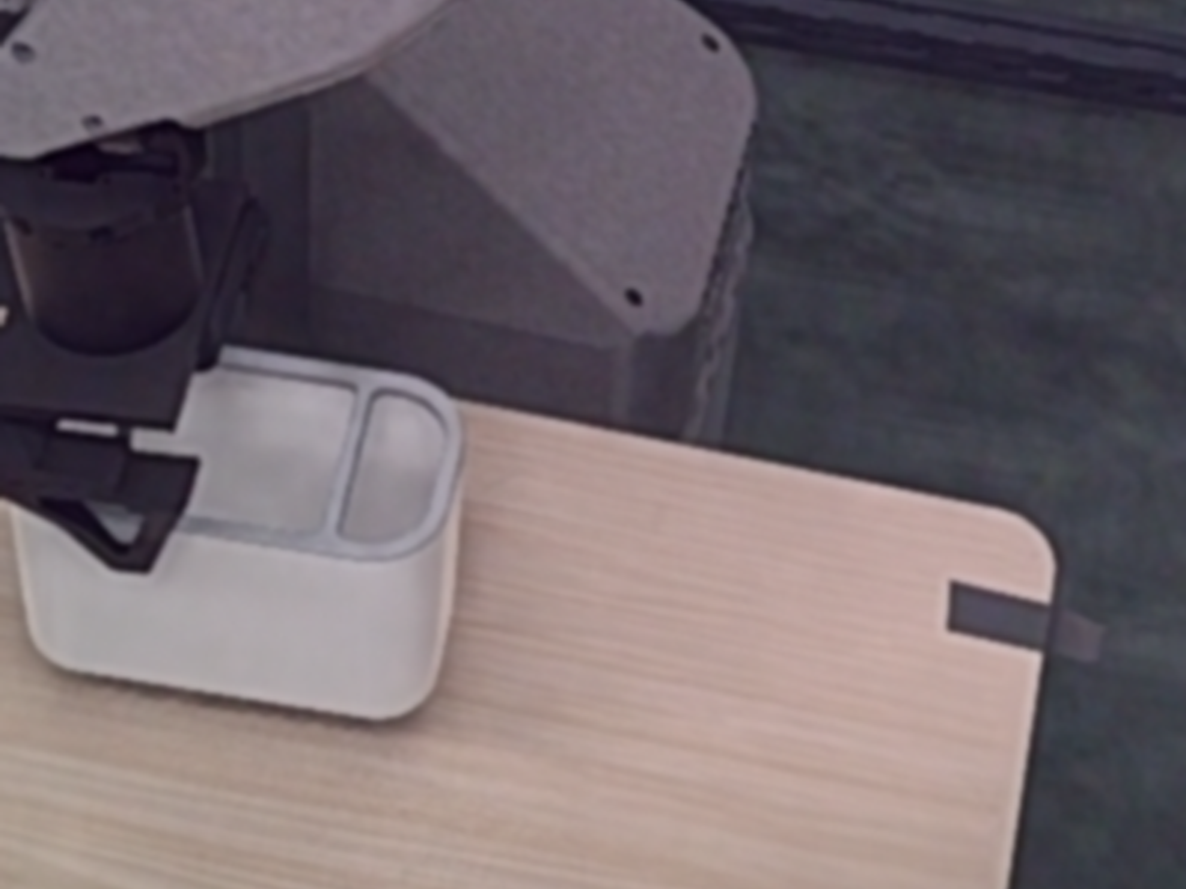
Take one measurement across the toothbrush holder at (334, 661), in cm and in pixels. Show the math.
True span ~ 15.5 cm
Edge pixels: (30, 631), (454, 583)
Span in the image = sqrt((454 - 30)**2 + (631 - 583)**2) = 427 px
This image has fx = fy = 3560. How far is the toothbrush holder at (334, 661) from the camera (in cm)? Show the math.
Depth = focal length * true span / span in the image = 3560 * 15.5 / 427 = 129.2 cm
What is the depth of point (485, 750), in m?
1.289
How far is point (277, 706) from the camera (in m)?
1.293
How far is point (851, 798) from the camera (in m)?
1.291
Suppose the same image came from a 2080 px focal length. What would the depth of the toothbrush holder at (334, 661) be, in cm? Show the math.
Depth = focal length * true span / span in the image = 2080 * 15.5 / 427 = 75.5 cm
